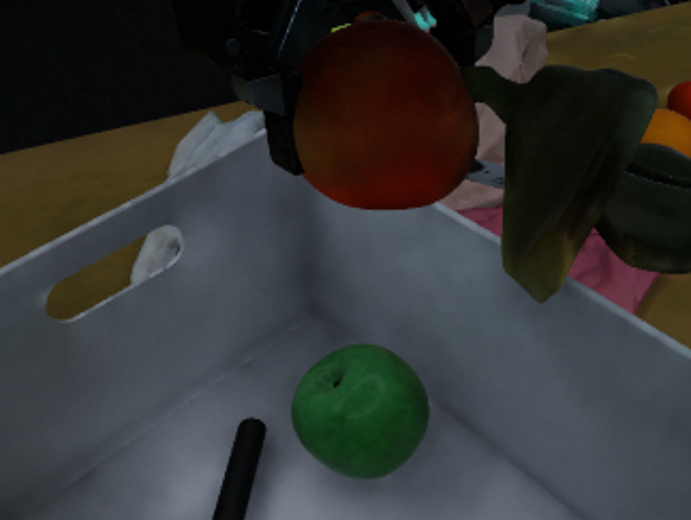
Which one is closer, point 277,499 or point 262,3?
point 262,3

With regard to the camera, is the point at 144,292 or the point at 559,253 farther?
the point at 144,292

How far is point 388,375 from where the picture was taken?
0.45 meters

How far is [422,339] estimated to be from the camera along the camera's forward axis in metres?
0.50

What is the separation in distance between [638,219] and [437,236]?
0.19 metres

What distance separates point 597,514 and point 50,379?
1.052 ft

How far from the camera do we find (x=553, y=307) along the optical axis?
40.0cm

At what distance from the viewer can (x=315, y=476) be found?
49.7cm

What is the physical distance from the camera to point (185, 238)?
19.23 inches

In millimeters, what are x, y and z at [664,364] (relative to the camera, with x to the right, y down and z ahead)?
(144, 47, 361)

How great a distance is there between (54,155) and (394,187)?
56.4cm

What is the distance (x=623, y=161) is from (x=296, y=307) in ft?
1.28

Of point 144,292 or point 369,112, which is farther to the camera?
point 144,292

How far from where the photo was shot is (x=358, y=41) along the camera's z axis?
288mm

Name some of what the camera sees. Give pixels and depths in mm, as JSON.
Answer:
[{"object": "green apple", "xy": [390, 409], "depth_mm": 442}]

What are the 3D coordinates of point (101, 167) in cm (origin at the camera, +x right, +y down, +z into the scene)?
(-22.2, -8.3, 75.2)

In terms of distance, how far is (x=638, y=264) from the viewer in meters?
0.24

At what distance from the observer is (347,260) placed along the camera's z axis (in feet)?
1.71
